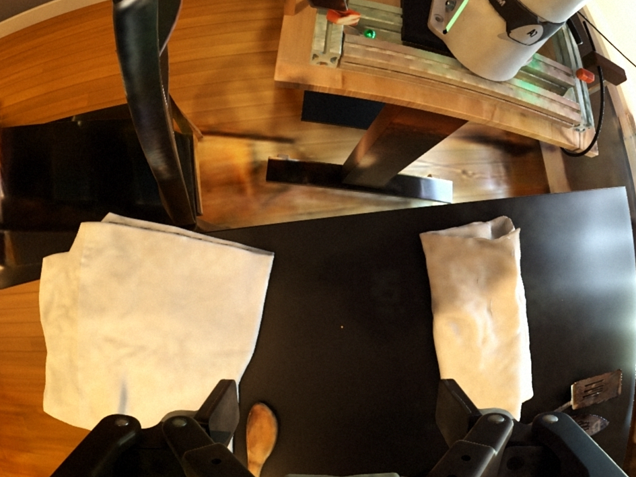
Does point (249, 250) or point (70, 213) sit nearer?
point (249, 250)

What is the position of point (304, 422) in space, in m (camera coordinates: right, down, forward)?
(-0.018, 0.228, 0.401)

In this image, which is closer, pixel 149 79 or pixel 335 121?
pixel 149 79

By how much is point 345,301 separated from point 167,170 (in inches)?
10.11

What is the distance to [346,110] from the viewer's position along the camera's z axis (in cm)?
113.0

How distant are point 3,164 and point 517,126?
1.135 metres

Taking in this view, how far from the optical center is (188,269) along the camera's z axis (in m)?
0.385

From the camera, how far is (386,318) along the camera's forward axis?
0.425 meters

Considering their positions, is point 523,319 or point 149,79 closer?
point 149,79

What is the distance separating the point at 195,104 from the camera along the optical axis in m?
1.166

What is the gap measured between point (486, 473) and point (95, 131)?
88.2cm

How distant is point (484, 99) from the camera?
476 mm

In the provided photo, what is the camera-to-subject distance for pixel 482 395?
1.218 feet

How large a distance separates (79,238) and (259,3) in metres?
1.296

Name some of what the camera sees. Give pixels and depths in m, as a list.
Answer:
- metal spatula (577, 389): 0.451 m
- folded white towel (480, 364): 0.376 m
- wooden spoon (262, 438): 0.385 m

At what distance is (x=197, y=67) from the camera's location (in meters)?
1.177

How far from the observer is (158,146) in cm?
30.1

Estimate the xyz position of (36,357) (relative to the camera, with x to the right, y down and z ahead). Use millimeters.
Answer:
(-1080, 458, 1008)
